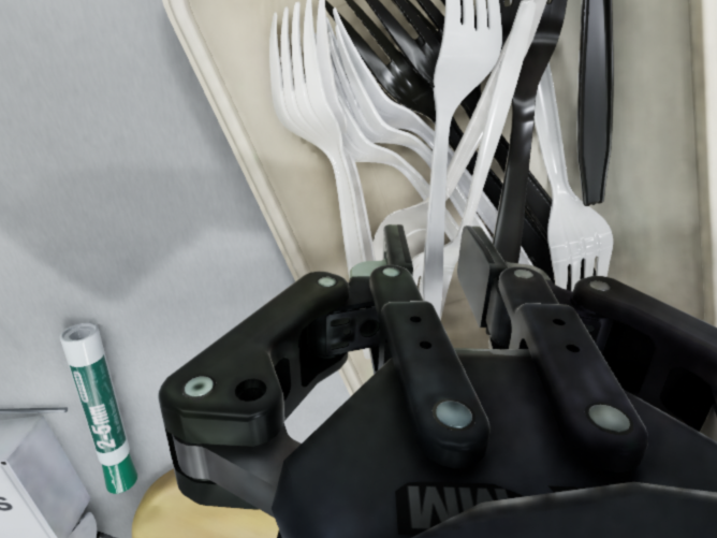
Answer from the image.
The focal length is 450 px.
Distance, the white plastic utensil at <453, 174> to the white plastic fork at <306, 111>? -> Approximately 65 mm.
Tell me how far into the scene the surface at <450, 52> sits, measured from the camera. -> Approximately 153 mm.
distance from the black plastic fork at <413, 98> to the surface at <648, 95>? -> Approximately 82 mm.
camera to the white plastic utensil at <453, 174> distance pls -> Approximately 182 mm.
